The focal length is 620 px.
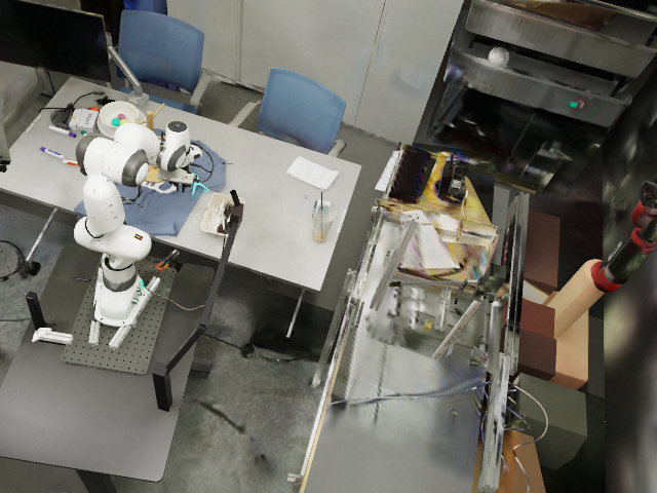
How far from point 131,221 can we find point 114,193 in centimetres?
81.6

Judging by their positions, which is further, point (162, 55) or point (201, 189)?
point (162, 55)

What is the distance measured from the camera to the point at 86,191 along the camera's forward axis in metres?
1.773

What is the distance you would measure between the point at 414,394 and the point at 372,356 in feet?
0.701

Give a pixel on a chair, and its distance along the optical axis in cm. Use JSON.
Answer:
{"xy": [312, 110], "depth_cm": 315.8}

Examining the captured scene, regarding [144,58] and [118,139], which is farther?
[144,58]

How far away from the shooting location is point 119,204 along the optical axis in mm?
1851

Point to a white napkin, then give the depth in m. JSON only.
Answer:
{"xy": [317, 174], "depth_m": 2.925}

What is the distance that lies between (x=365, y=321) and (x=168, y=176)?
0.968 metres

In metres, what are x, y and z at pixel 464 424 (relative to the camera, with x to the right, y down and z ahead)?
(0.510, 0.668, 2.336)

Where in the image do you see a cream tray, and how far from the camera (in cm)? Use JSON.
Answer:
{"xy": [219, 199], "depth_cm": 271.9}

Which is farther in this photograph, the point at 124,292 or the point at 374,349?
the point at 374,349

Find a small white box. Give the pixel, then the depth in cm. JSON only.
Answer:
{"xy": [90, 118], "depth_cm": 286.3}

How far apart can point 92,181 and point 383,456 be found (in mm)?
1367

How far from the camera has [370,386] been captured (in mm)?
2360

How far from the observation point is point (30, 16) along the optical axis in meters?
2.571

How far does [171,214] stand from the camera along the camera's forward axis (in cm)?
265.7

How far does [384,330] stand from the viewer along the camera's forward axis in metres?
2.505

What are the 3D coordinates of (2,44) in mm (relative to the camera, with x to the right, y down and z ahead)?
(-1464, -906, 2713)

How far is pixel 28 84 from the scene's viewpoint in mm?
3679

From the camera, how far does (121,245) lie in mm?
1980
